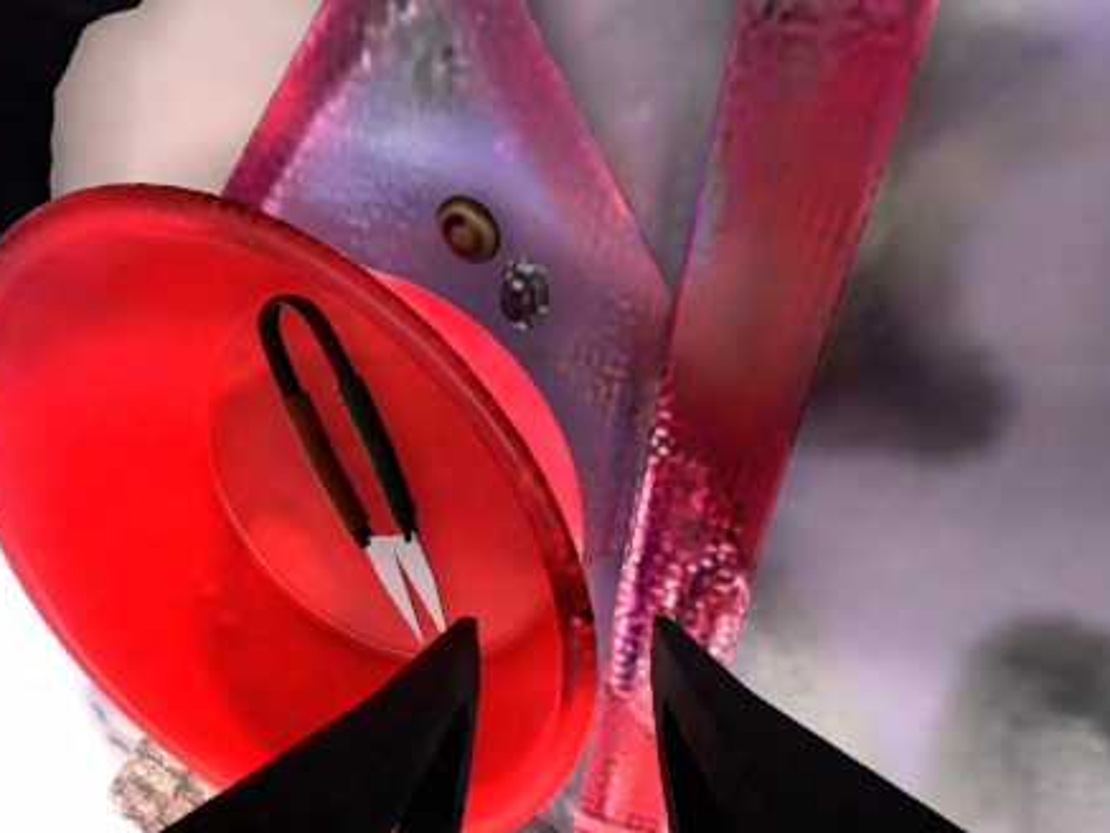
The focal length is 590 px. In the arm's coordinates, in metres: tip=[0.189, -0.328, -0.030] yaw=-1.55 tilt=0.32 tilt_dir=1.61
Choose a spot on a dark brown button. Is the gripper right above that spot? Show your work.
Dark brown button: at (468, 214)
Going straight down, the gripper lands at: (577, 616)
Gap right in the picture ~ -0.032 m
Gap up in the picture ~ 0.074 m
Picture right, in the arm's axes = (cos(yaw), sin(yaw)) = (cos(-1.55), sin(-1.55)) = (0.021, -1.000)
Picture up, in the arm's axes = (-sin(yaw), cos(yaw)) = (1.000, 0.021)
Move = gap right * picture right + gap up * picture up = -0.032 * (0.021, -1.000) + 0.074 * (1.000, 0.021) = (0.073, 0.034) m
New position = tip + move = (0.189, -0.328) + (0.073, 0.034) = (0.262, -0.294) m
Distance to move = sqrt(0.073**2 + 0.034**2) = 0.081 m
Lined up (within 0.02 m)? 0.081 >= 0.02, so no
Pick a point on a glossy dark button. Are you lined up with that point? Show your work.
Glossy dark button: at (524, 280)
Going straight down, the gripper lands at: (577, 616)
Gap right in the picture ~ -0.020 m
Gap up in the picture ~ 0.061 m
Picture right, in the arm's axes = (cos(yaw), sin(yaw)) = (cos(-1.55), sin(-1.55)) = (0.021, -1.000)
Picture up, in the arm's axes = (-sin(yaw), cos(yaw)) = (1.000, 0.021)
Move = gap right * picture right + gap up * picture up = -0.020 * (0.021, -1.000) + 0.061 * (1.000, 0.021) = (0.061, 0.021) m
New position = tip + move = (0.189, -0.328) + (0.061, 0.021) = (0.250, -0.307) m
Distance to move = sqrt(0.061**2 + 0.021**2) = 0.065 m
Lined up (within 0.02 m)? 0.065 >= 0.02, so no
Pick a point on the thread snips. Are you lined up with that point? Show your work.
Thread snips: at (328, 471)
Going straight down, the gripper lands at: (577, 616)
Gap right in the picture ~ -0.079 m
Gap up in the picture ~ 0.009 m
Picture right, in the arm's axes = (cos(yaw), sin(yaw)) = (cos(-1.55), sin(-1.55)) = (0.021, -1.000)
Picture up, in the arm's axes = (-sin(yaw), cos(yaw)) = (1.000, 0.021)
Move = gap right * picture right + gap up * picture up = -0.079 * (0.021, -1.000) + 0.009 * (1.000, 0.021) = (0.007, 0.079) m
New position = tip + move = (0.189, -0.328) + (0.007, 0.079) = (0.196, -0.249) m
Distance to move = sqrt(0.007**2 + 0.079**2) = 0.079 m
Lined up (within 0.02 m)? 0.079 >= 0.02, so no
